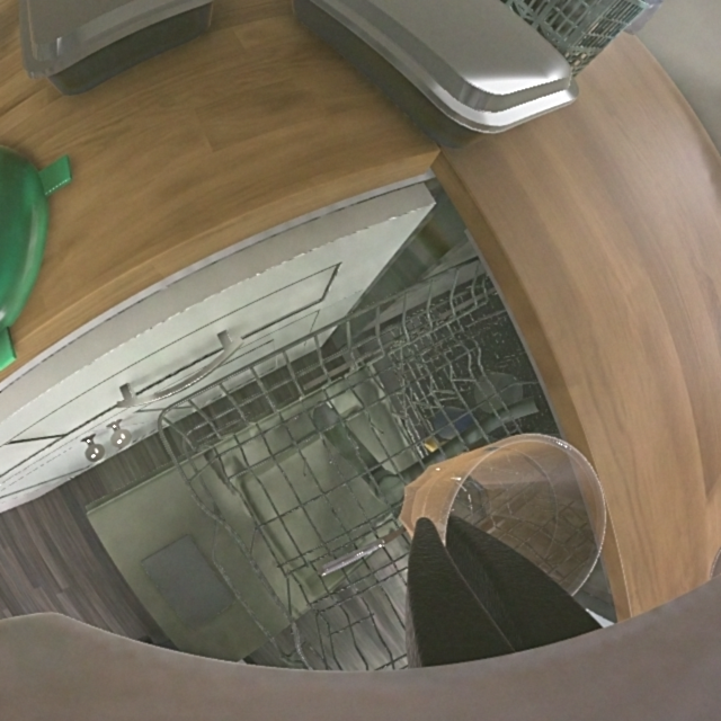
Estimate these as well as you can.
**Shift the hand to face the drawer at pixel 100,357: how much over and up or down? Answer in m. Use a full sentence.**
Depth aside, aligning with the drawer at pixel 100,357 needs a move of 0.192 m to the left and 0.078 m up.

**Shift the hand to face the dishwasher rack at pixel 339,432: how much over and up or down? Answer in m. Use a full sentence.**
Depth aside, aligning with the dishwasher rack at pixel 339,432 needs a move of 0.051 m to the left and 0.000 m up.

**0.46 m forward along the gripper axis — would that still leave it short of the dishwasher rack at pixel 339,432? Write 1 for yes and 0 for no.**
0

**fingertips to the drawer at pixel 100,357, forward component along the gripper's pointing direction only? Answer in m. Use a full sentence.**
Measured along the approach axis, the fingertips are short of the drawer at pixel 100,357 by 0.042 m.

